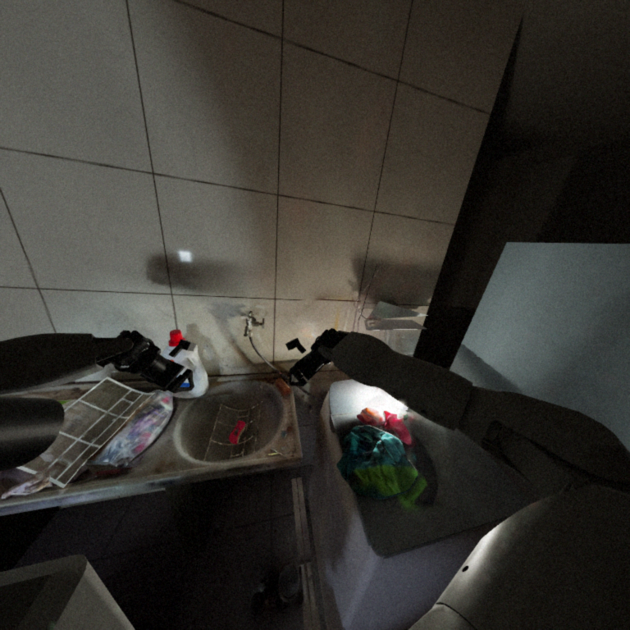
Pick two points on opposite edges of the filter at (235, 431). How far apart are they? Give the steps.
True size ≈ 21.6 cm
Endpoints: (213, 428), (257, 434)
Size in pixels = √((257 - 213)² + (434 - 428)²) = 44 px
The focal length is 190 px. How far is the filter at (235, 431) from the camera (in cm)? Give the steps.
Distance = focal length × true size / size in pixels = 190 × 21.6 / 44 = 93.3 cm
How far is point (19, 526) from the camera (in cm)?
100.1
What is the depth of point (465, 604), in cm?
14.7
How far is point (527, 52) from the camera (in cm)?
94.5
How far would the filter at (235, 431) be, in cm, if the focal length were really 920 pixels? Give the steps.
Distance = focal length × true size / size in pixels = 920 × 21.6 / 44 = 451.6 cm
